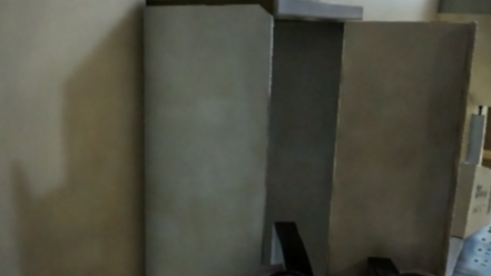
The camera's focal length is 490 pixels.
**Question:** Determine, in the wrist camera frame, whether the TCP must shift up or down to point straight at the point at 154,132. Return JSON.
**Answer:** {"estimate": "up"}

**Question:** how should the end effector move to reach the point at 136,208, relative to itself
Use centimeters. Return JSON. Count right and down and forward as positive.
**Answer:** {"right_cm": -6.5, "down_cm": -0.9, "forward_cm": 1.3}

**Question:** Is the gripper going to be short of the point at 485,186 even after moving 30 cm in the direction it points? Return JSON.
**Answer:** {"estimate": false}

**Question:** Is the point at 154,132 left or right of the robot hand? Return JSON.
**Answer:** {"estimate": "left"}

